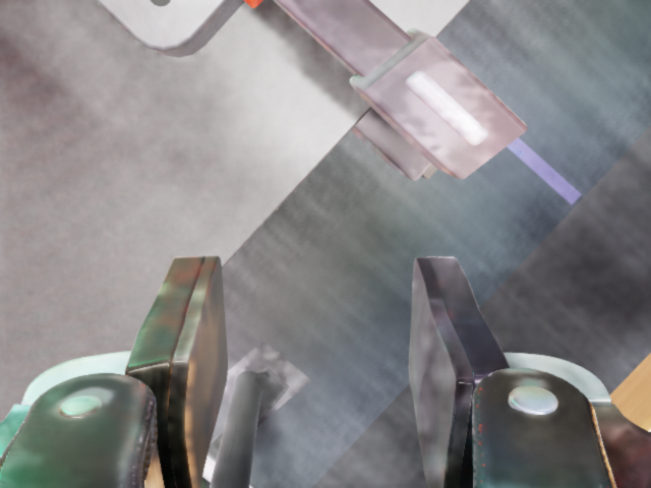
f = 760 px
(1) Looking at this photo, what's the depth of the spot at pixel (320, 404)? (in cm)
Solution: around 111 centimeters
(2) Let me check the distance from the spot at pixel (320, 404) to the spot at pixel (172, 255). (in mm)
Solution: around 922 millimeters
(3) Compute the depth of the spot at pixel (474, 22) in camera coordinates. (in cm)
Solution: around 103 centimeters
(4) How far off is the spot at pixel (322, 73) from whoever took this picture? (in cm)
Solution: around 21 centimeters
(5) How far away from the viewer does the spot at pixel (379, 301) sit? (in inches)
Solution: around 43 inches
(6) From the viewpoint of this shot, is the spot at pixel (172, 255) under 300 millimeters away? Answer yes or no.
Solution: yes
